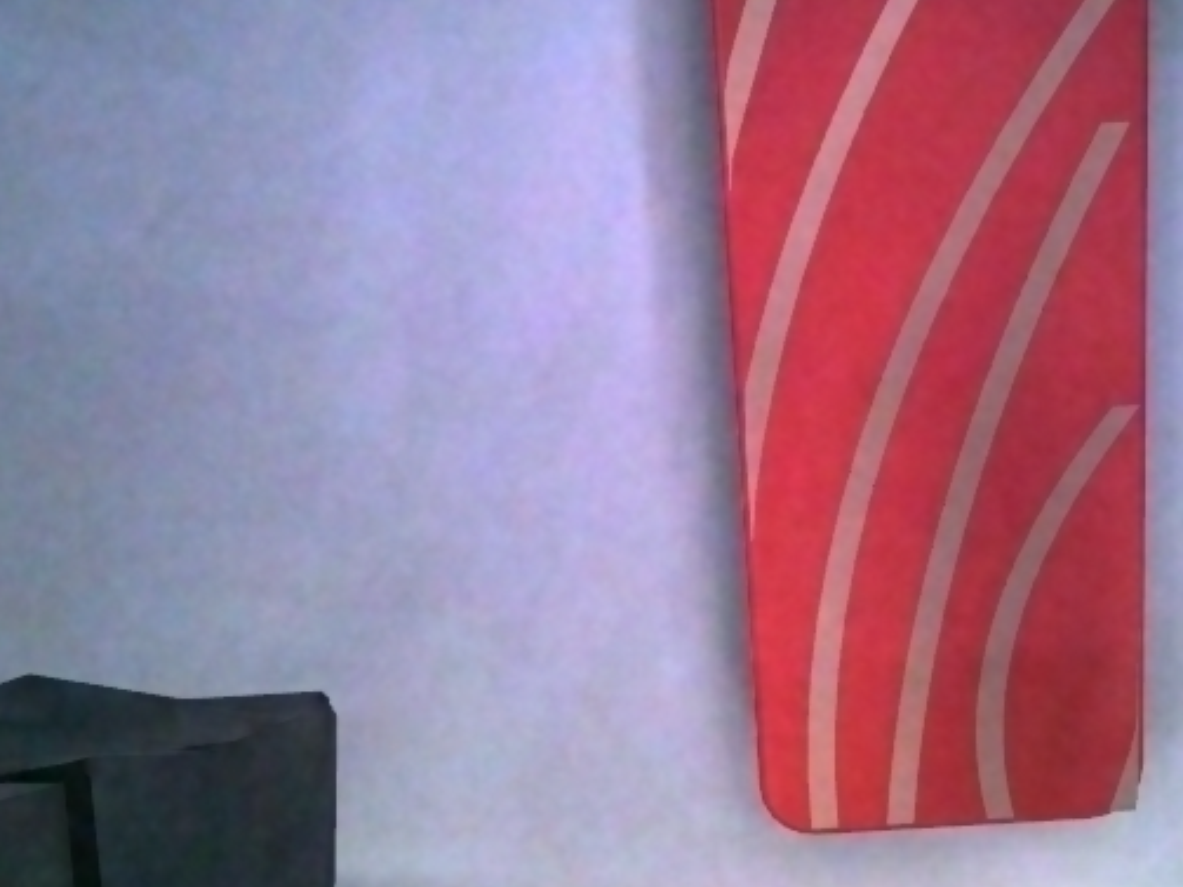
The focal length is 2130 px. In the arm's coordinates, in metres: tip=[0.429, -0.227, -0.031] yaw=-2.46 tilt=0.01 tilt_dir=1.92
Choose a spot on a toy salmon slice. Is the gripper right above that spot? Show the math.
Toy salmon slice: at (984, 525)
Going straight down, the gripper lands at: (890, 455)
Gap right in the picture ≈ 0.006 m
Gap up in the picture ≈ -0.005 m
Picture right, in the arm's axes = (cos(yaw), sin(yaw)) = (cos(-2.46), sin(-2.46)) = (-0.777, -0.630)
Picture up, in the arm's axes = (-sin(yaw), cos(yaw)) = (0.630, -0.777)
Move = gap right * picture right + gap up * picture up = 0.006 * (-0.777, -0.630) + (-0.005) * (0.630, -0.777) = (-0.008, 0.000) m
Goal = tip + move = (0.429, -0.227) + (-0.008, 0.000) = (0.421, -0.227) m
Distance to move = sqrt((-0.008)^2 + 0.000^2) = 0.008 m
Lined up (within 0.02 m)? 0.008 < 0.02, so yes
